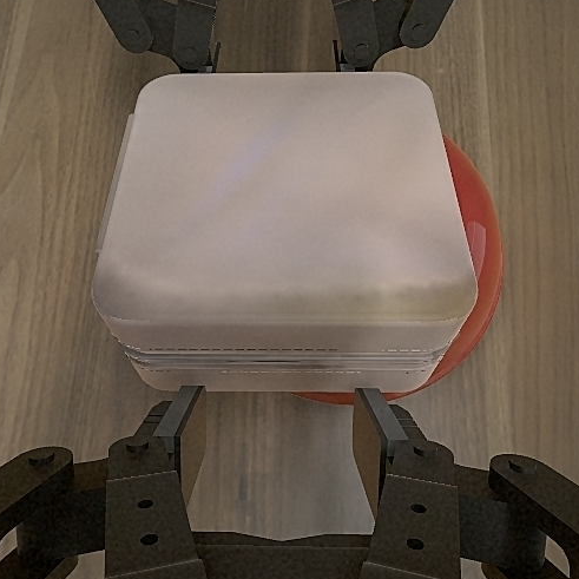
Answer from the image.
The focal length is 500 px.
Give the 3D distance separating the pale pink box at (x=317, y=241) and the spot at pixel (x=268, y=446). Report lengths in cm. Estimated: 14.3 cm.
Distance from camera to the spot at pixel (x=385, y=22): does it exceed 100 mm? Yes.
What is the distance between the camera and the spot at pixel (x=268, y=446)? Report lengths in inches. Roughly 9.5 in from the viewpoint.
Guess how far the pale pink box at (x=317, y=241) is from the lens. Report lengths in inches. Looks like 5.1 in.
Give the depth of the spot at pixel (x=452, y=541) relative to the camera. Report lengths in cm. The camera is 7.3 cm from the spot at pixel (x=452, y=541).
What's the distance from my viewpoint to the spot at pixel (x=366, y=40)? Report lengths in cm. Looks like 16.7 cm.
